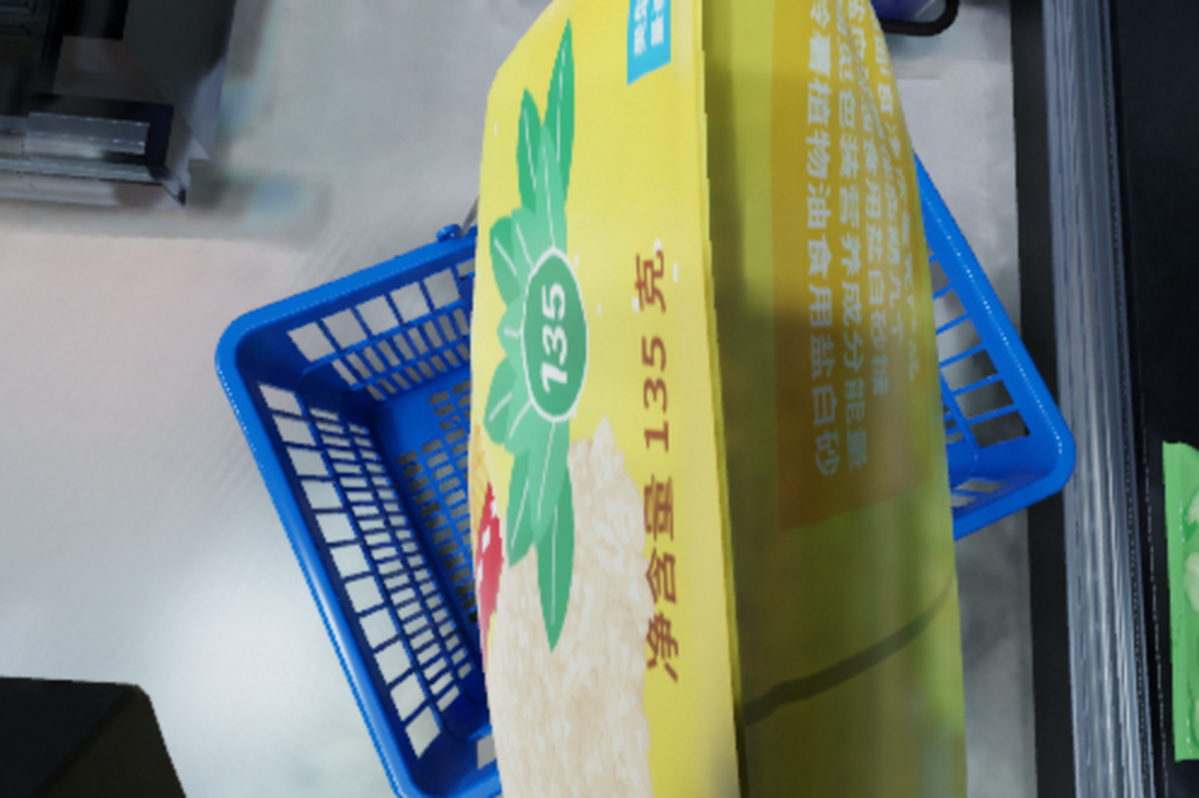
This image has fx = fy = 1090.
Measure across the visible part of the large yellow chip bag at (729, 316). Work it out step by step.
True size ≈ 6.2 cm
Opposite edges: (470, 336), (933, 302)
Size in the image = √((933 − 470)² + (336 − 302)²) = 464 px
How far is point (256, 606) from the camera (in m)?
0.717
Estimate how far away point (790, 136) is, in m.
0.113
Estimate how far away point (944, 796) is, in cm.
14.0
